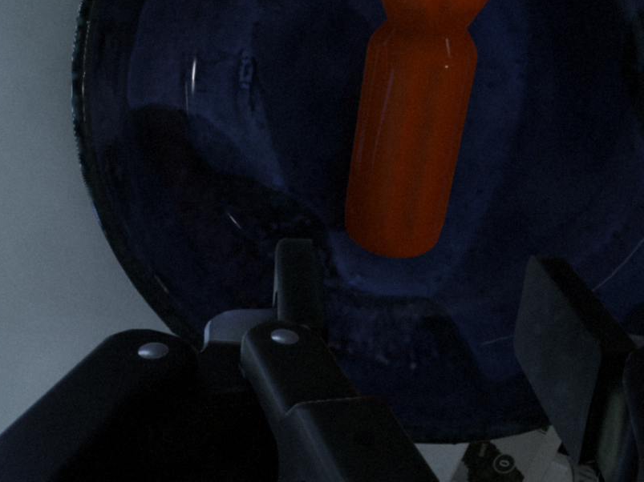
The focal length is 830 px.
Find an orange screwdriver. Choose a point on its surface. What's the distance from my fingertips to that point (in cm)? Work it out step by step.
Where the fingertips would meet: pixel (414, 288), depth ~ 16.7 cm
Orange screwdriver: pixel (394, 162), depth ~ 23.4 cm
Ahead = object depth - fingertip depth = 23.4 - 16.7 = 6.7 cm
Right of the fingertips ~ 0.9 cm
Down from the fingertips ~ -2.6 cm
Total distance = sqrt(ahead**2 + right**2 + down**2) = sqrt(6.7**2 + 0.9**2 + (-2.6)**2) = 7.2 cm
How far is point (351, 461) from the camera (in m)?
0.086
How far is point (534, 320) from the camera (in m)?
0.157
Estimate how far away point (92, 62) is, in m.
0.217
